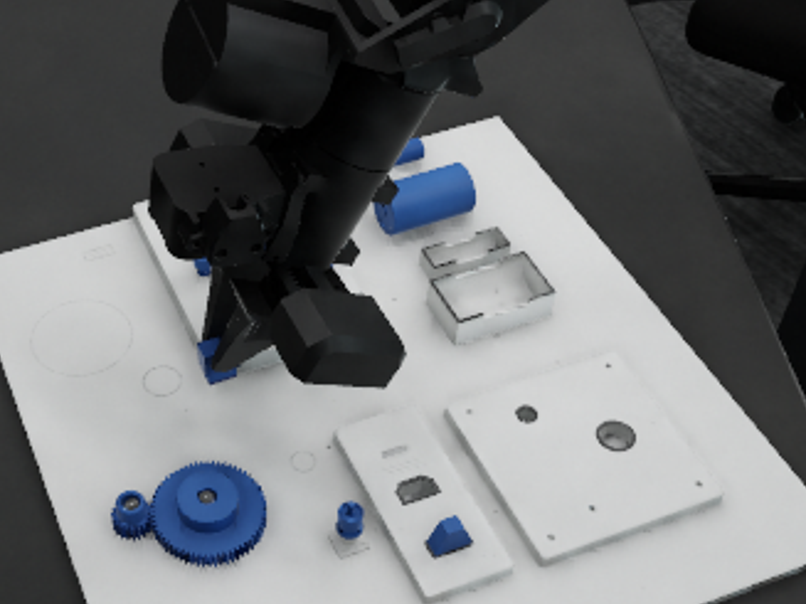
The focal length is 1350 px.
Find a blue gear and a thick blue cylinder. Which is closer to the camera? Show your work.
Blue gear: pixel (131, 526), depth ≈ 71.3 cm
Thick blue cylinder: pixel (437, 200), depth ≈ 85.5 cm
Depths: 71.3 < 85.5
Closer to the camera: blue gear
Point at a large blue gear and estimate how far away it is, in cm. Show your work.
Location: (181, 516)
Edges: (150, 514), (266, 514)
Size in pixels = 266 - 150 = 116 px
Actual size ≈ 6.2 cm
Distance = focal length · actual size / size in pixels = 1350 · 6.2 / 116 = 72.2 cm
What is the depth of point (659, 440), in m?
0.74
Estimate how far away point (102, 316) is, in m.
0.83
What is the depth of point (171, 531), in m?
0.71
